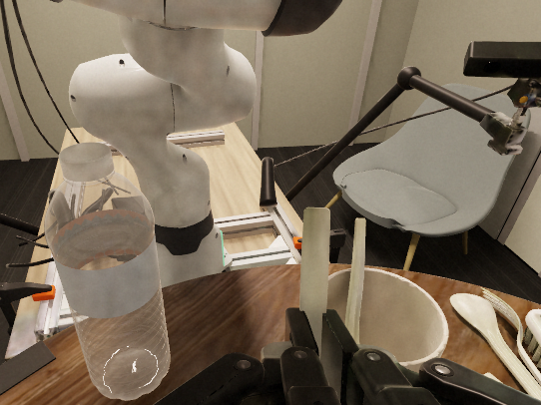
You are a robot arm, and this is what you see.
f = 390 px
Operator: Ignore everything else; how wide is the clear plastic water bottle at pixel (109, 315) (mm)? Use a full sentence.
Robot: The true width of the clear plastic water bottle at pixel (109, 315) is 58 millimetres.
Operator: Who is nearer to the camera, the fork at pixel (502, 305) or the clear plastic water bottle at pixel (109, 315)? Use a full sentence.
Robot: In this photo, of the fork at pixel (502, 305) and the clear plastic water bottle at pixel (109, 315), the one closer to the camera is the clear plastic water bottle.
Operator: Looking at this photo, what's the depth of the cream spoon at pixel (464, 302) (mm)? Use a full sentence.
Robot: The camera is separated from the cream spoon at pixel (464, 302) by 370 millimetres.
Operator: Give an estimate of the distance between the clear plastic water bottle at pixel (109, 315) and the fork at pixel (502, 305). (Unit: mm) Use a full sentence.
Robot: Measured in 3D, the distance from the clear plastic water bottle at pixel (109, 315) to the fork at pixel (502, 305) is 351 millimetres.
